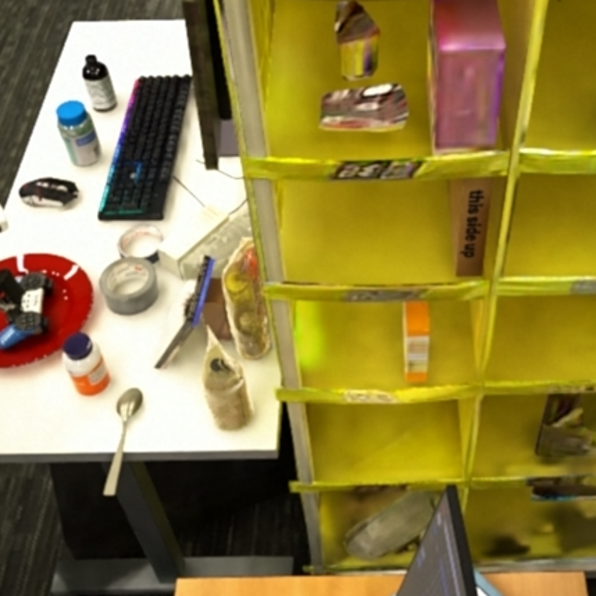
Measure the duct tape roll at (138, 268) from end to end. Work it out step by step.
True size ≈ 9.9 cm
Edges: (102, 294), (156, 276)
Apparent size = √((156 - 102)² + (294 - 276)²) = 57 px
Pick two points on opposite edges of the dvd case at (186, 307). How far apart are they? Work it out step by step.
True size ≈ 18.6 cm
Edges: (170, 362), (201, 258)
Apparent size = √((201 - 170)² + (362 - 258)²) = 109 px
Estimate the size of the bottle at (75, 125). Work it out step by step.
True size ≈ 14.6 cm
Edges: (67, 100), (89, 166)
Apparent size = √((89 - 67)² + (166 - 100)²) = 70 px
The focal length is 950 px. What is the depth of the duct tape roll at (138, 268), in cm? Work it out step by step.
Depth = focal length · true size / apparent size = 950 · 9.9 / 57 = 165.0 cm
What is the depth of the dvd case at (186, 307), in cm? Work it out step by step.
Depth = focal length · true size / apparent size = 950 · 18.6 / 109 = 162.1 cm
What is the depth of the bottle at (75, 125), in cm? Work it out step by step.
Depth = focal length · true size / apparent size = 950 · 14.6 / 70 = 198.1 cm
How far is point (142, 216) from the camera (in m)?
1.875
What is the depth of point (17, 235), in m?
1.870
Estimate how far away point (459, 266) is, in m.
1.227
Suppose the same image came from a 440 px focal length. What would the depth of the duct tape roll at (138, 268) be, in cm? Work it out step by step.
Depth = focal length · true size / apparent size = 440 · 9.9 / 57 = 76.4 cm
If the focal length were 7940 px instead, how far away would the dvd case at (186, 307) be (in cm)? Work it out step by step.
Depth = focal length · true size / apparent size = 7940 · 18.6 / 109 = 1354.9 cm
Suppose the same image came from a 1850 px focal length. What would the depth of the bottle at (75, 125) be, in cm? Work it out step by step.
Depth = focal length · true size / apparent size = 1850 · 14.6 / 70 = 385.9 cm
